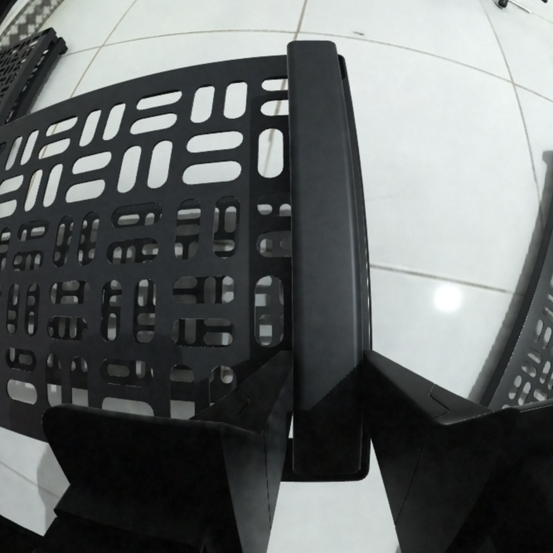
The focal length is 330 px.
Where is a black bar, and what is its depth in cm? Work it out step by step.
Location: (339, 274)
Edges: (291, 258), (359, 257)
Size in the image = √((359 − 291)² + (258 − 257)²) = 68 px
True size ≈ 2.2 cm
Depth = focal length × true size / size in the image = 330 × 2.2 / 68 = 10.7 cm
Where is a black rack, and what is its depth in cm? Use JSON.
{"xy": [168, 271], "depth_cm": 13.8}
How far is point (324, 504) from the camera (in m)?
0.32
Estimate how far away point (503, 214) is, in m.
0.36
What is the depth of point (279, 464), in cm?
7.6
